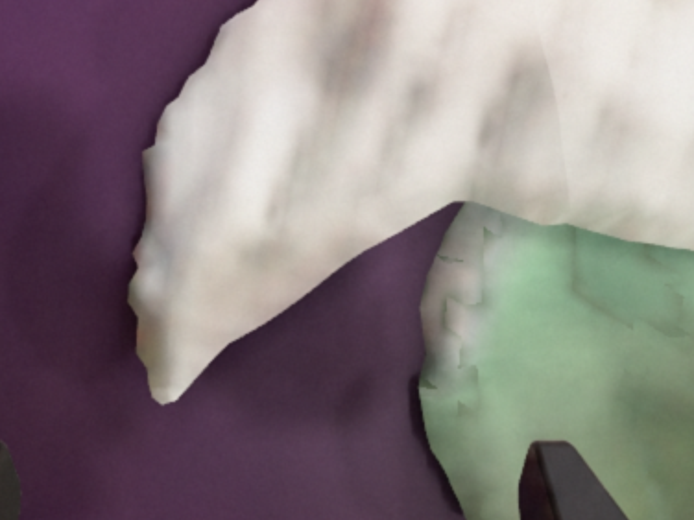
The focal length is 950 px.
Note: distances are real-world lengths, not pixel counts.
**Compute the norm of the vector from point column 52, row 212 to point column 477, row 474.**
Just about 165 mm.

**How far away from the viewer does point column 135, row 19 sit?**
It's about 319 mm away.

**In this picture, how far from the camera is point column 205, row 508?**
Approximately 326 mm.

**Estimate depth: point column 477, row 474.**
I'd say 298 mm.

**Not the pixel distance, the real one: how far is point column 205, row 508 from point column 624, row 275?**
Looks like 160 mm.

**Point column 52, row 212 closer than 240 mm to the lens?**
no

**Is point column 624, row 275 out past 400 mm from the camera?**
no

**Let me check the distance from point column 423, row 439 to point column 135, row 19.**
I get 173 mm.

